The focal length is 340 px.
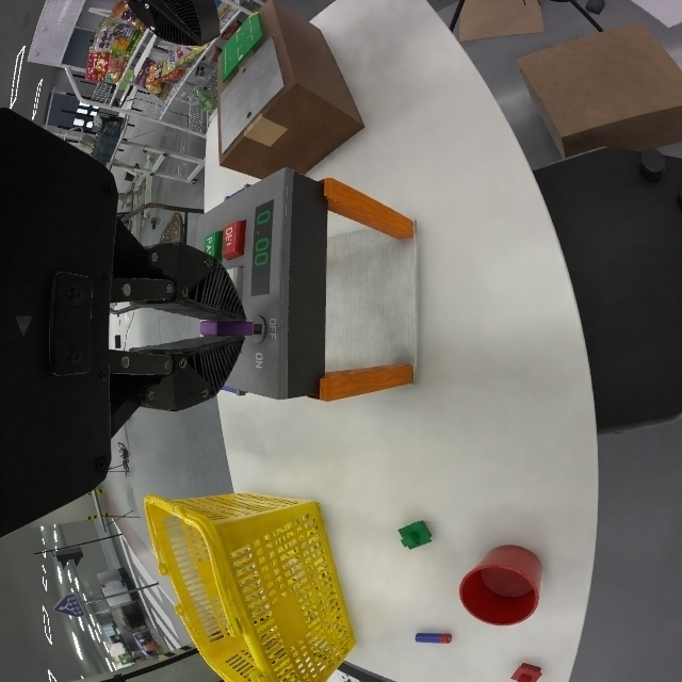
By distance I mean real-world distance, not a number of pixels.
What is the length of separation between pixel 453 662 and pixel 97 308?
52.2cm

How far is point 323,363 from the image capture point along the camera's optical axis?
0.784ft

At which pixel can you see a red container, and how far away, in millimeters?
(515, 574), 247 millimeters

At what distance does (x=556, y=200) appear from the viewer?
535mm

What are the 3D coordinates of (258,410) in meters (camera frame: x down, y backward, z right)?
(0.112, -0.518, -0.132)

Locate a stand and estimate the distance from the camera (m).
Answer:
(357, 287), 0.375 m

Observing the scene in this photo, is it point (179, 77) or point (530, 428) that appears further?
point (179, 77)

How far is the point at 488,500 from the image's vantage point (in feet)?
0.915

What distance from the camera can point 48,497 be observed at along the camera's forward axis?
4.5 centimetres

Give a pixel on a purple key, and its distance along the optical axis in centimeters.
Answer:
(243, 330), 19.7 centimeters

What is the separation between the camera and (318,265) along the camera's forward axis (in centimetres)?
23.2

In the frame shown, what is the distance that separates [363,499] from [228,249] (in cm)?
31.9

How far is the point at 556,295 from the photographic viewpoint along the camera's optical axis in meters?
0.242

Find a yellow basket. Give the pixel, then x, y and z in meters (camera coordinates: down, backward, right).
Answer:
(264,515), at (0.207, -0.354, -0.090)

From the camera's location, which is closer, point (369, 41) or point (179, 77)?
point (369, 41)

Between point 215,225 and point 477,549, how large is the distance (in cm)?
40.4

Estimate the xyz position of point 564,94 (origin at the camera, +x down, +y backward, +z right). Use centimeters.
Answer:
(-61.2, -54.0, 55.4)

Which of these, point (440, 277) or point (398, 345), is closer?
point (440, 277)

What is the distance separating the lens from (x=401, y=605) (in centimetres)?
33.7

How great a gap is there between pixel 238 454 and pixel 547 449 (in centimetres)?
50.1

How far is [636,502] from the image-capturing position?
0.590 meters
